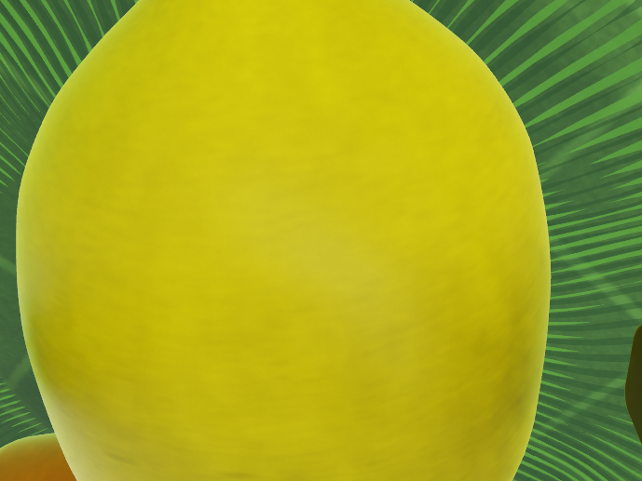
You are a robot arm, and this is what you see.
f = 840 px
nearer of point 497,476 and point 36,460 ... point 497,476
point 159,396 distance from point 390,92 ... 0.036 metres
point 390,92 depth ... 0.078 metres
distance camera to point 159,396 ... 0.077 metres
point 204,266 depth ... 0.073 metres
